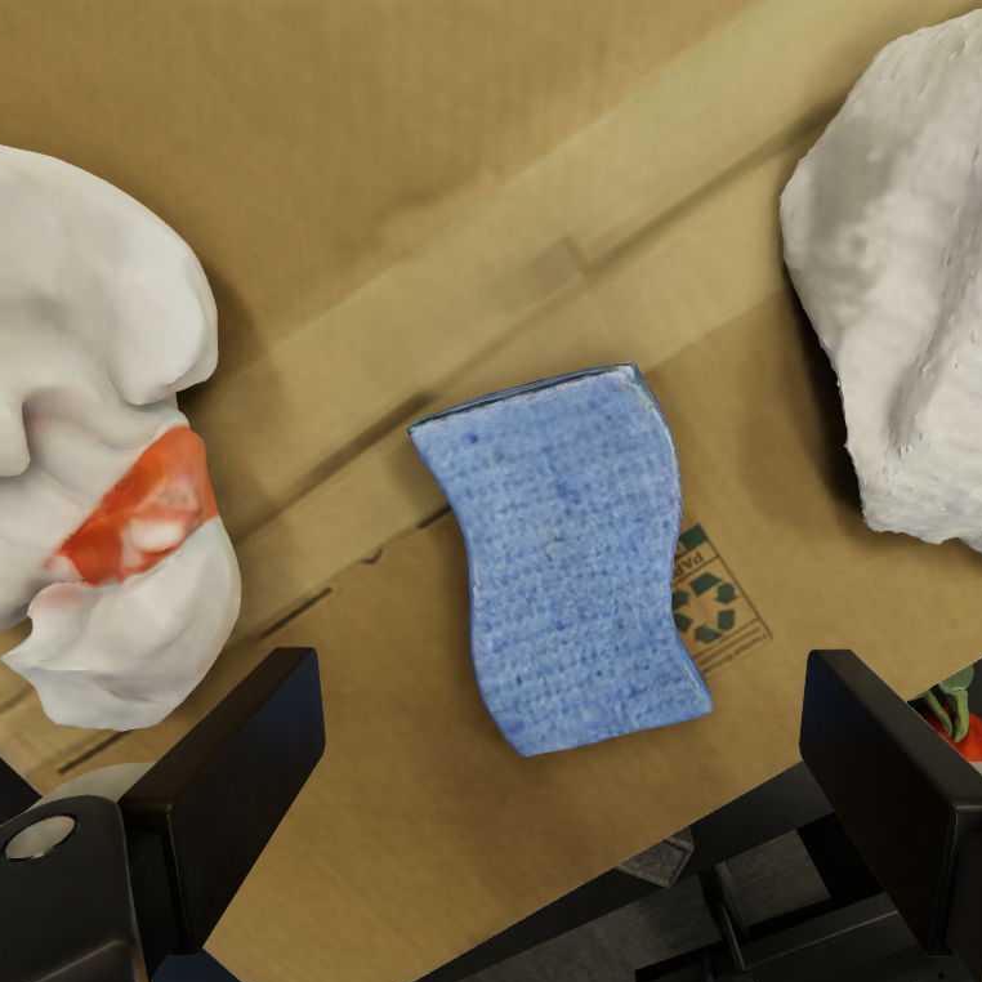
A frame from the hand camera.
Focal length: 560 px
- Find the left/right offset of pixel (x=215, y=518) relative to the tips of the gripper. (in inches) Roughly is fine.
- left 4 inches
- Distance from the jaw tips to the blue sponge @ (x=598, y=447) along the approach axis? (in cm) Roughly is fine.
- 5 centimetres
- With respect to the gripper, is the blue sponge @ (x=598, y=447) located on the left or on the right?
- right
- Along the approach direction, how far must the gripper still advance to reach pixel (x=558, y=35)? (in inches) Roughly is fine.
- 3 inches
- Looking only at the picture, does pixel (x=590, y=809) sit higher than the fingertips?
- no
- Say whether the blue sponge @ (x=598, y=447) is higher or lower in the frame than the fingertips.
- higher
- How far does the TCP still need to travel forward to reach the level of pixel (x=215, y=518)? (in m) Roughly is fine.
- 0.05 metres
